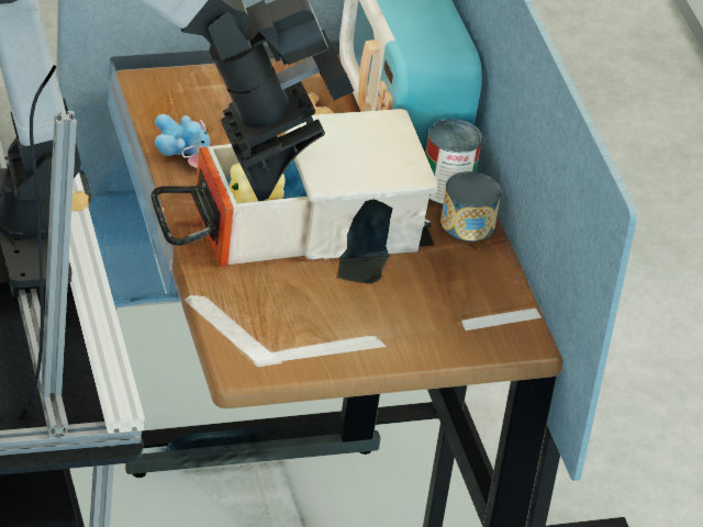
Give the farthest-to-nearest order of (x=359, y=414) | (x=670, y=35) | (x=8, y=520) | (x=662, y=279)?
(x=670, y=35) → (x=662, y=279) → (x=359, y=414) → (x=8, y=520)

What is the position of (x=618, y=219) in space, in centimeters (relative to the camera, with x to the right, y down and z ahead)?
(27.8, -4.6, 298.4)

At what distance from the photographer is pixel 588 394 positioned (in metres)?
3.121

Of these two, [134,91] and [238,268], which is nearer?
[238,268]

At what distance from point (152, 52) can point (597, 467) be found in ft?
3.073

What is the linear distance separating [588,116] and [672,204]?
1.462 meters

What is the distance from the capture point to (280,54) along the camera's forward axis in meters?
3.116

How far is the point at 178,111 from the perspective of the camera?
136.13 inches

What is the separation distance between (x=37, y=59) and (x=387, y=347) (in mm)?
499

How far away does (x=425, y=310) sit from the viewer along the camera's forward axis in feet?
10.570

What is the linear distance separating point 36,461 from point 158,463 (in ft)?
2.963

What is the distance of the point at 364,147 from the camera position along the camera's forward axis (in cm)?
327.3

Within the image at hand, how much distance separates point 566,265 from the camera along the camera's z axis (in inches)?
124.23

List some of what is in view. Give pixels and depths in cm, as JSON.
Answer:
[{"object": "low tin can", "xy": [460, 200], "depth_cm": 329.8}, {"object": "white drawer box", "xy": [361, 160], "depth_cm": 325.4}, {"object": "blue elephant", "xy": [167, 142], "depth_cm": 335.7}]

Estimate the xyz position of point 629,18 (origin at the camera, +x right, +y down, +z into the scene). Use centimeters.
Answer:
(47.4, -41.8, 489.2)

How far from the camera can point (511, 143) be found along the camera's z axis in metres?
3.304

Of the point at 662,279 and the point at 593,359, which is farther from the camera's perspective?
the point at 662,279

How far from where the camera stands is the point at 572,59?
4.779 metres
